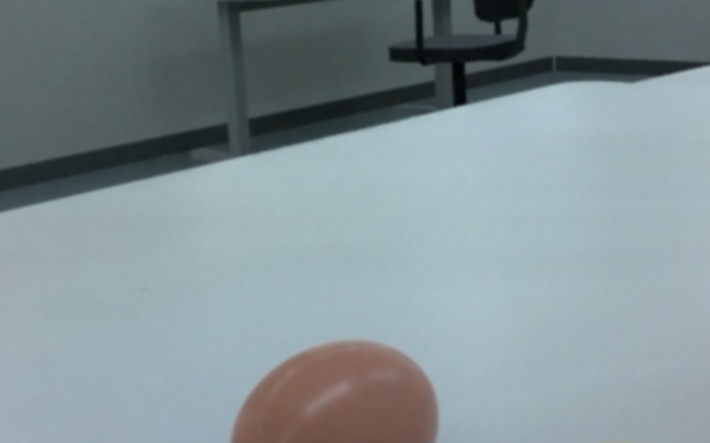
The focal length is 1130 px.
- Work out how far the surface at (425, 442) is from the camera's viewpoint.
- About 26.7 cm.
- the surface at (649, 334) vs the surface at (185, 230), which is further away
- My answer is the surface at (185, 230).
- I'm wondering how far the surface at (649, 334) is from the surface at (425, 442).
- I'd say 15.0 cm.
- what depth is the surface at (73, 318) at
- Looks like 43.9 cm.
